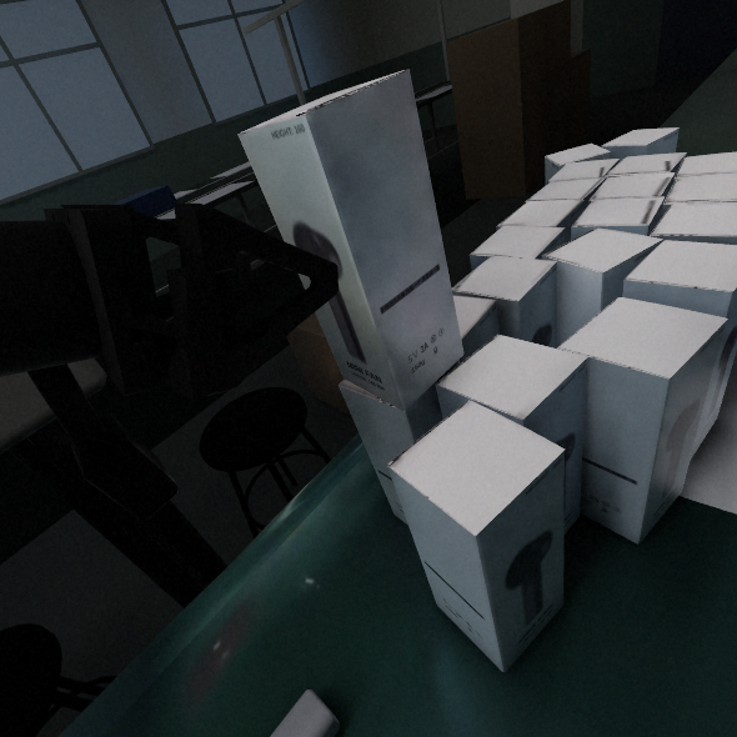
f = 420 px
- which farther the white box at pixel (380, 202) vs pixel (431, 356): pixel (431, 356)
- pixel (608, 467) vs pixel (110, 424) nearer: pixel (110, 424)
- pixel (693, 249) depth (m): 0.346
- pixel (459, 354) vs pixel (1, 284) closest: pixel (1, 284)
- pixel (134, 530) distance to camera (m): 0.661
